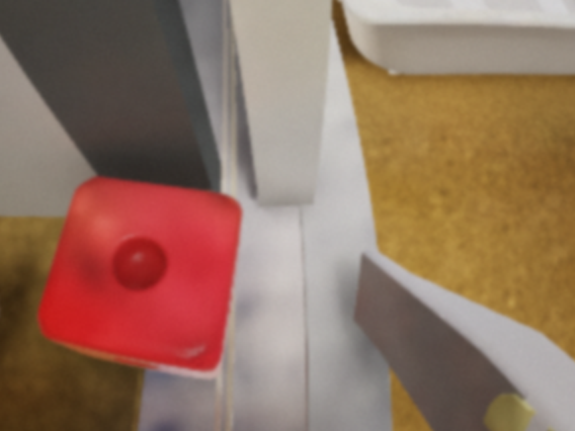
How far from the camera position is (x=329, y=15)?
0.063 metres

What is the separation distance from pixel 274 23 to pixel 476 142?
15.73 inches

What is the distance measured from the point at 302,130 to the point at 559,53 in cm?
46.0

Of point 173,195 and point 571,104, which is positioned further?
point 571,104

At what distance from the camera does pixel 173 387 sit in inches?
4.17

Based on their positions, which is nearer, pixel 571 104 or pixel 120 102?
pixel 120 102

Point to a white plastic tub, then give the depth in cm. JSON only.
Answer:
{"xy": [409, 1], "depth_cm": 48.7}

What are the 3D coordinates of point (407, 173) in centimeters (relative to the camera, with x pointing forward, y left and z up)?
(40.0, -11.0, 3.6)

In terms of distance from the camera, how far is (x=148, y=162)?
0.314 feet

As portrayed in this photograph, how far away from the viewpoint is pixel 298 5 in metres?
0.060

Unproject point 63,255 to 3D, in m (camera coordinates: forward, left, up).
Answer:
(0.079, 0.042, -0.009)

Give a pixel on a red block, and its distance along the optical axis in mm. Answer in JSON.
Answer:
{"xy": [110, 257], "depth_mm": 80}

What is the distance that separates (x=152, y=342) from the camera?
0.246 feet

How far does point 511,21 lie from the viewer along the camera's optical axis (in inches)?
13.59

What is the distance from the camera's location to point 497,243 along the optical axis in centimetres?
37.5

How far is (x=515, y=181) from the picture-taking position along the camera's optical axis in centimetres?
39.8

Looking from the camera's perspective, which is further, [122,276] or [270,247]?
[270,247]

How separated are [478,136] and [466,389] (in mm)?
406
